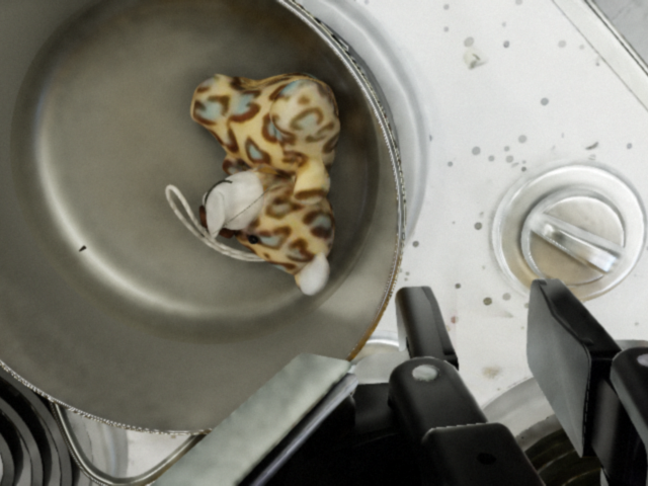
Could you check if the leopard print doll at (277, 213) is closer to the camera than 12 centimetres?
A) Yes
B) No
B)
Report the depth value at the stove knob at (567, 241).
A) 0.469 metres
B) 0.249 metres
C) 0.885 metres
B)
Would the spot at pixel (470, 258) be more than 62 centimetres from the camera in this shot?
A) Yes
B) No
B)
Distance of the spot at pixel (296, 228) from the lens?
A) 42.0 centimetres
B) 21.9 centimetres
B)
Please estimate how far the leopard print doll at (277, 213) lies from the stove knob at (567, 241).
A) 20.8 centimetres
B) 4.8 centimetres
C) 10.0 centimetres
C)
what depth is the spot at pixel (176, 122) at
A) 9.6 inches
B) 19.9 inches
A)
